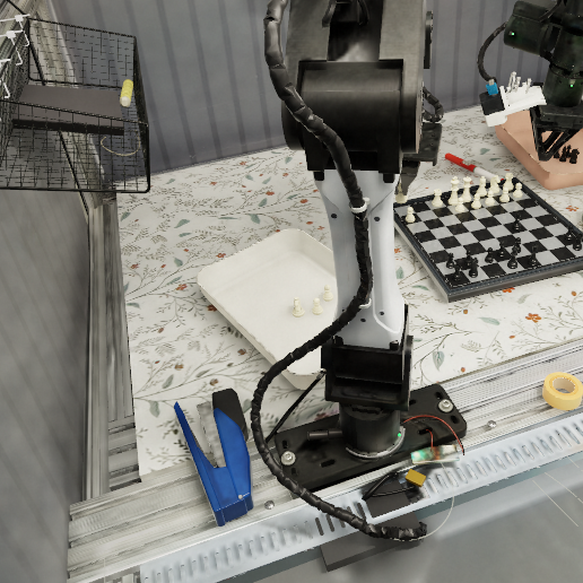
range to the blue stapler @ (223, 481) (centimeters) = 59.5
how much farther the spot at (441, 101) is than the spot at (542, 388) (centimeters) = 64.3
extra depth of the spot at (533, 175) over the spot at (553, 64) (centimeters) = 22.0
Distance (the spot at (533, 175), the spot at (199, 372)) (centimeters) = 69.2
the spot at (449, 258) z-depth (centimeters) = 81.2
